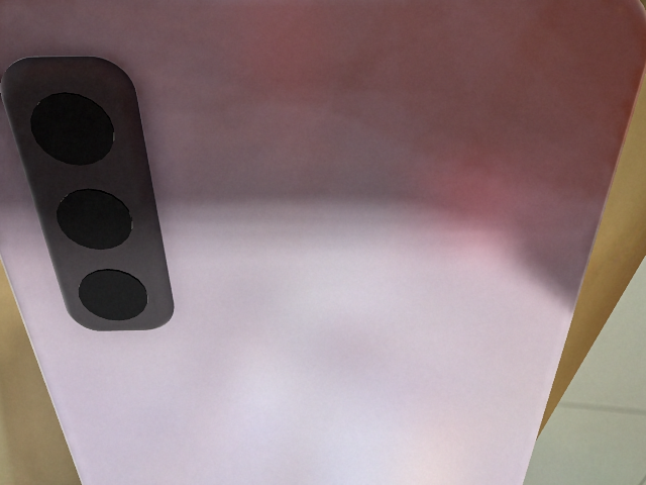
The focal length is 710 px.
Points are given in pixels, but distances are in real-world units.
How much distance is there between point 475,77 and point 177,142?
0.031 metres

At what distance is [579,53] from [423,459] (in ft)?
0.215

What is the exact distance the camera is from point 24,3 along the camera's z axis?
64 mm

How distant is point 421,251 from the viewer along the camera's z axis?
83 mm

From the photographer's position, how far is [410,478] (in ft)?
0.367

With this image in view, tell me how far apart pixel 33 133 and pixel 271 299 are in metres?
0.033

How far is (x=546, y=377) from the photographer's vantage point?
0.321 ft

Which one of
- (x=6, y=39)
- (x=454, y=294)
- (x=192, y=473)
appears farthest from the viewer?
(x=192, y=473)

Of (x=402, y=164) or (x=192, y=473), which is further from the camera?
(x=192, y=473)

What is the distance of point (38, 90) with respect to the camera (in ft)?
0.223

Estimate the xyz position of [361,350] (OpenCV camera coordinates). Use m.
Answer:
(0.005, 0.014, 0.093)

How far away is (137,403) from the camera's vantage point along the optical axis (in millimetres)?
99

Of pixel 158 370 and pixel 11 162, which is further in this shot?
pixel 158 370

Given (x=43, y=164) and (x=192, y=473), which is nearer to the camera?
(x=43, y=164)

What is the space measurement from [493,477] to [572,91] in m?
0.066

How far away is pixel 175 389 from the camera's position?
97mm

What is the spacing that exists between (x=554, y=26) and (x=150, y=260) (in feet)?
0.161

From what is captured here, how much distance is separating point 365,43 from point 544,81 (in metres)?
0.018

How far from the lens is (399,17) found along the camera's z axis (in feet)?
0.217

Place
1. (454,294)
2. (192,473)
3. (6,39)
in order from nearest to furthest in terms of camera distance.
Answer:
(6,39) → (454,294) → (192,473)

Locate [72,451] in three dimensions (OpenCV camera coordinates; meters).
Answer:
(-0.037, 0.031, 0.105)

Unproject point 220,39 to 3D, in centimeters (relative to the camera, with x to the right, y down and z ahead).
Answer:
(-1.0, -1.9, 6.7)

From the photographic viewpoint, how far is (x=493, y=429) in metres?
0.105
